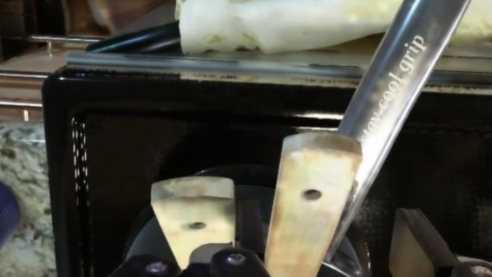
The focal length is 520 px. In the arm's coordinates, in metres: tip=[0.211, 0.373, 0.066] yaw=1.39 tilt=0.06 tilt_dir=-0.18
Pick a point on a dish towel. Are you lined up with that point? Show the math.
Dish towel: pixel (252, 13)
Spot straight below the gripper: (316, 210)
Gap right in the image ~ -0.021 m
Gap up in the image ~ 0.044 m
Image right, in the arm's axes = (cos(yaw), sin(yaw)) = (cos(1.39), sin(1.39)) = (0.180, 0.984)
Image up, in the arm's axes = (-sin(yaw), cos(yaw)) = (-0.984, 0.180)
Move = gap right * image right + gap up * image up = -0.021 * (0.180, 0.984) + 0.044 * (-0.984, 0.180) = (-0.047, -0.013) m
New position = tip + move = (0.211, 0.373) + (-0.047, -0.013) = (0.164, 0.360) m
Distance to move = sqrt((-0.047)**2 + (-0.013)**2) = 0.049 m
Lined up (within 0.02 m)? 0.049 >= 0.02, so no
